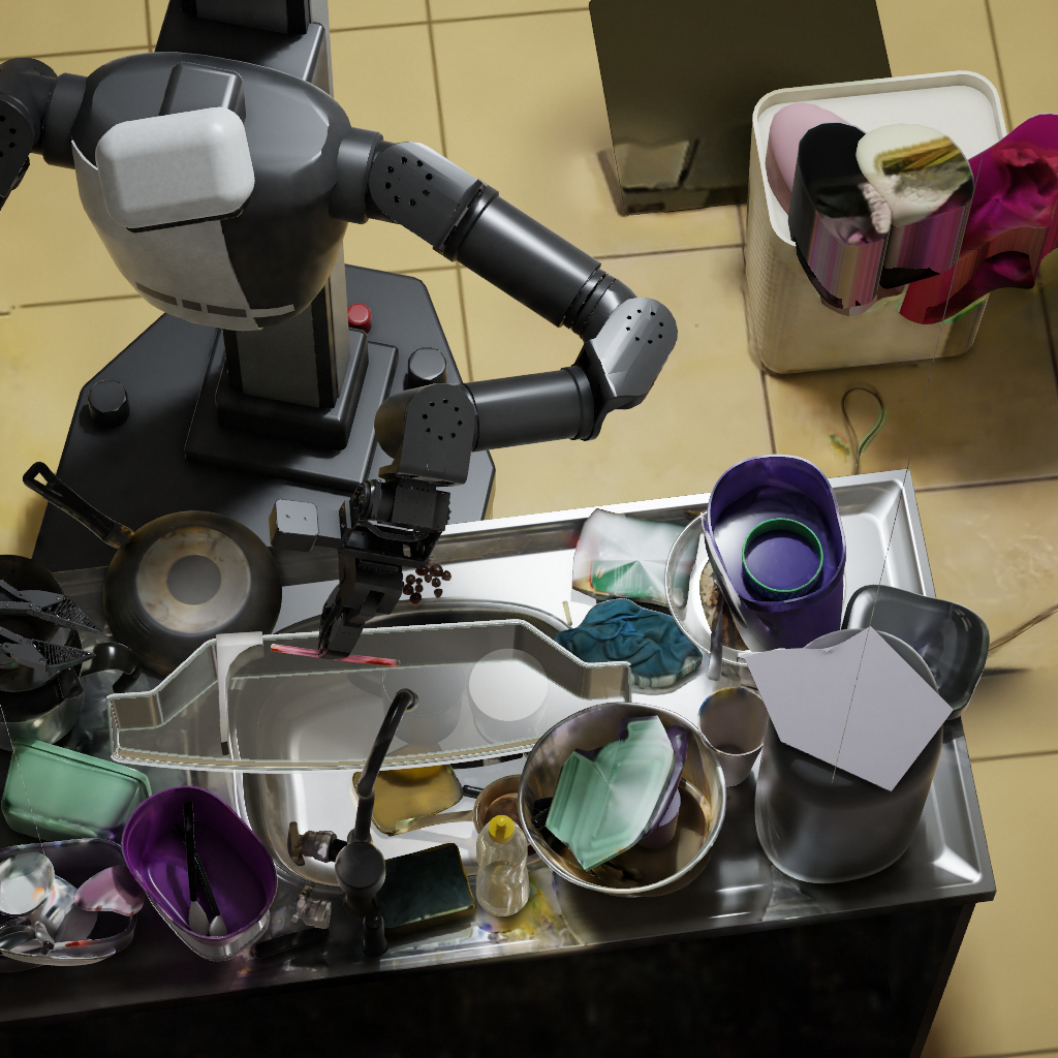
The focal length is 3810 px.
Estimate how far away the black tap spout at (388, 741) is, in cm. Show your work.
Physical size ≈ 17.6 cm
Opposite edges: (354, 833), (408, 689)
Size in pixels = sqrt((408 - 354)^2 + (833 - 689)^2) = 154 px
Depth = focal length * physical size / size in pixels = 3810 * 17.6 / 154 = 435.4 cm
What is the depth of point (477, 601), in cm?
450.5
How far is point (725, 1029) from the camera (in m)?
4.984
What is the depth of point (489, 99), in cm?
572.6
